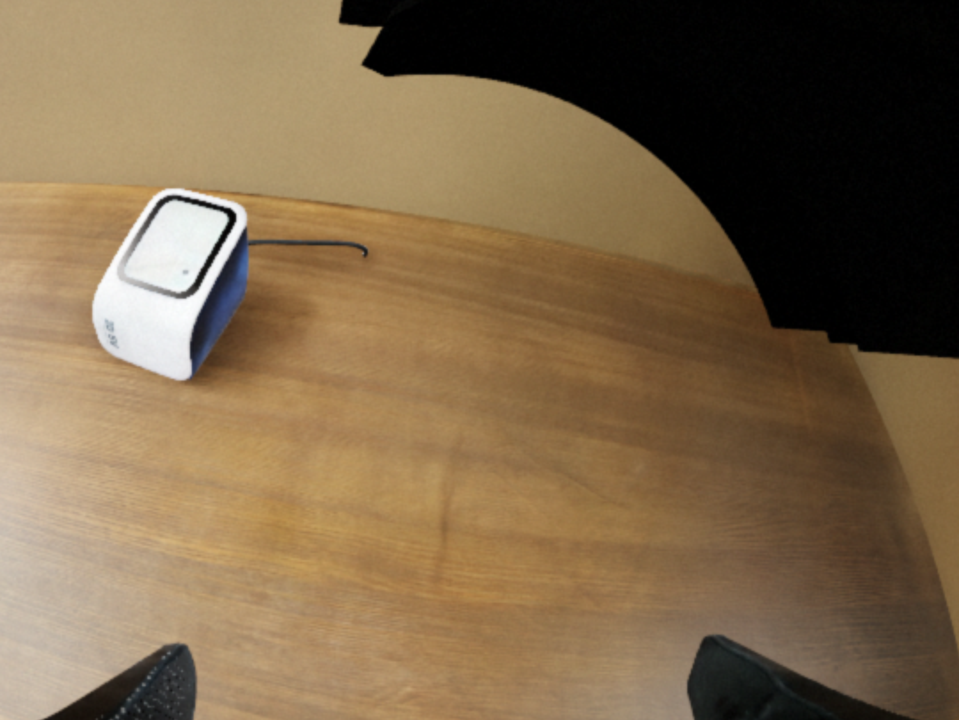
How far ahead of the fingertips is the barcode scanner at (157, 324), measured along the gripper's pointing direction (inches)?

I'd say 11.8 in.

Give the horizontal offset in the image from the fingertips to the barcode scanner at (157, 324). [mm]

About 184 mm left, I think.

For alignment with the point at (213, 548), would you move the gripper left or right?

That's left.

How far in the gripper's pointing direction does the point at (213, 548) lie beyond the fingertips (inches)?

8.6 in forward.

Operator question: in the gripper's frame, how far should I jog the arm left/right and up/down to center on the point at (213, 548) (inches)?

It's 5.1 in left and 4.6 in down.

